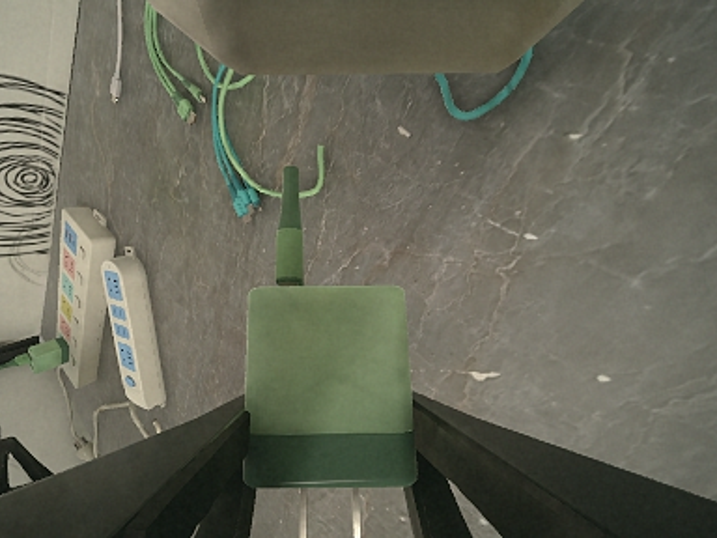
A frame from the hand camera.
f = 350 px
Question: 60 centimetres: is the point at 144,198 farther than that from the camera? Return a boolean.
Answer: False

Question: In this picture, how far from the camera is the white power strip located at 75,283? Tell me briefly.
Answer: Maybe 41.7 centimetres.

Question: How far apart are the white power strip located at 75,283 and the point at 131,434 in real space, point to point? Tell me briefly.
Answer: Just about 25.7 centimetres.

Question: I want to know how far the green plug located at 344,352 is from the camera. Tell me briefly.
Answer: Somewhere near 8.1 centimetres.

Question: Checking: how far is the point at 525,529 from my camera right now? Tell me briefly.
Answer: Looks like 4.2 centimetres.

